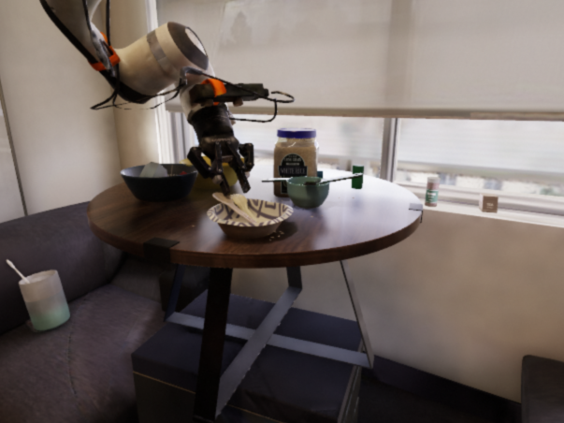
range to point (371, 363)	95 centimetres
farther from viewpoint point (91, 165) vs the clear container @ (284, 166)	Point (91, 165)
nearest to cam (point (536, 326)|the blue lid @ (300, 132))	The blue lid @ (300, 132)
